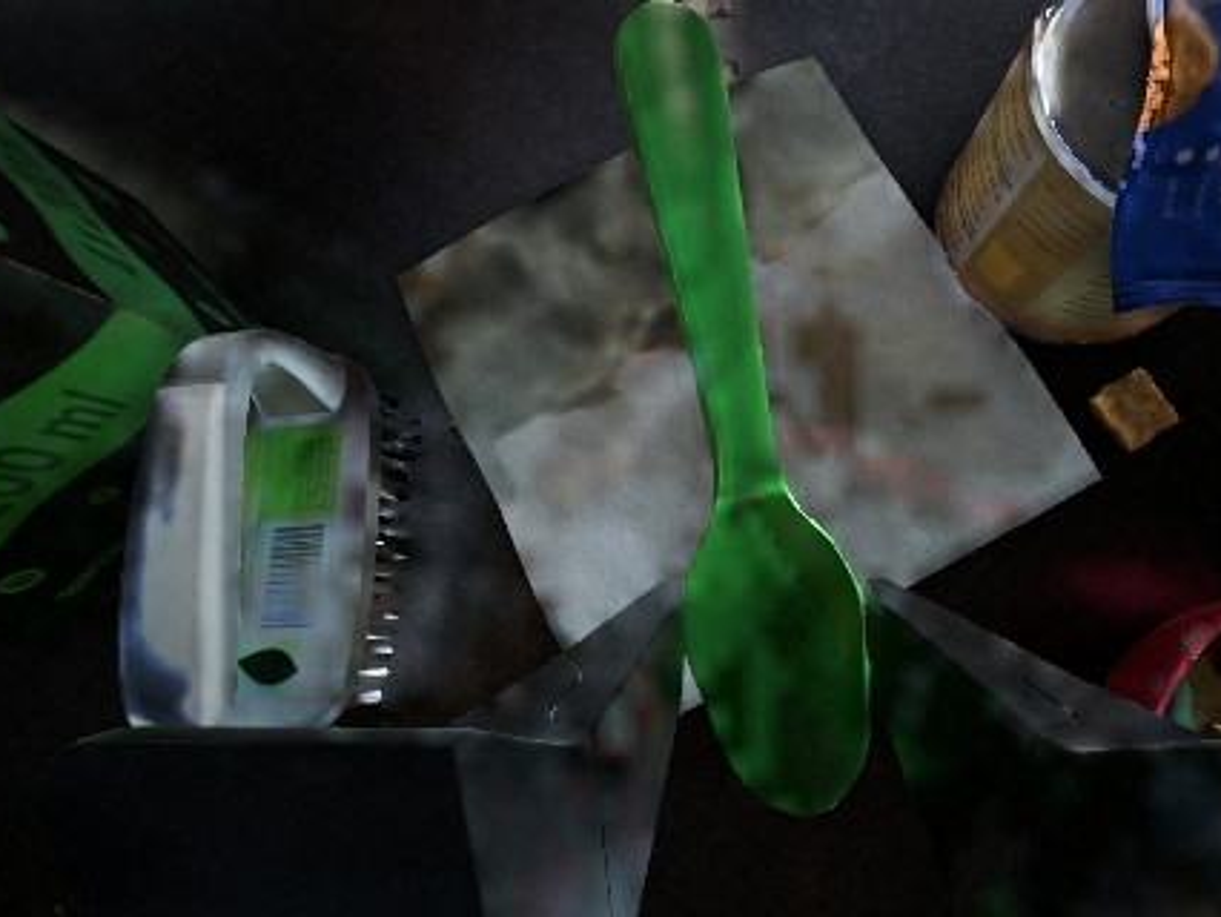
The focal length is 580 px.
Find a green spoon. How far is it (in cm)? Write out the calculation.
Position in the image: (803, 620)
Opposite edges: (700, 14), (797, 816)
Apparent span = sqrt((797 - 700)**2 + (816 - 14)**2) = 808 px
Actual span ~ 15.6 cm
Distance from the camera = focal length * actual span / apparent span = 580 * 15.6 / 808 = 11.2 cm
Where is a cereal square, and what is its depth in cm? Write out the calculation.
Position in the image: (1130, 394)
Opposite edges: (1112, 381), (1152, 437)
Apparent span = sqrt((1152 - 1112)**2 + (437 - 381)**2) = 69 px
Actual span ~ 2.0 cm
Distance from the camera = focal length * actual span / apparent span = 580 * 2.0 / 69 = 16.8 cm
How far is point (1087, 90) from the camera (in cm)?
13.7
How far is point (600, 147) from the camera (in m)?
0.207
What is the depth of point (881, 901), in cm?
15.9
